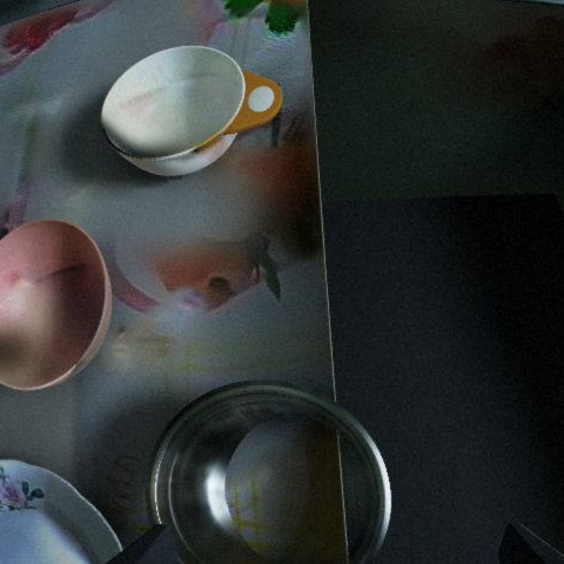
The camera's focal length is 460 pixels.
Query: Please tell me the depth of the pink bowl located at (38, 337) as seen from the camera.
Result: 0.293 m
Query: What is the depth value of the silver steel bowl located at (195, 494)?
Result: 0.245 m
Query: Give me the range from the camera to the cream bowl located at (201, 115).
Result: 0.349 m
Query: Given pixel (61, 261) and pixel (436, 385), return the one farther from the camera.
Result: pixel (436, 385)
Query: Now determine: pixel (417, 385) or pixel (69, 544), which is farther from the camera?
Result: pixel (417, 385)
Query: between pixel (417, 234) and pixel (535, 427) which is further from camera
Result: pixel (417, 234)
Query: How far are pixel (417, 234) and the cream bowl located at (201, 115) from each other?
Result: 0.907 m
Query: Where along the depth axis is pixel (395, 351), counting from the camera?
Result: 1.064 m
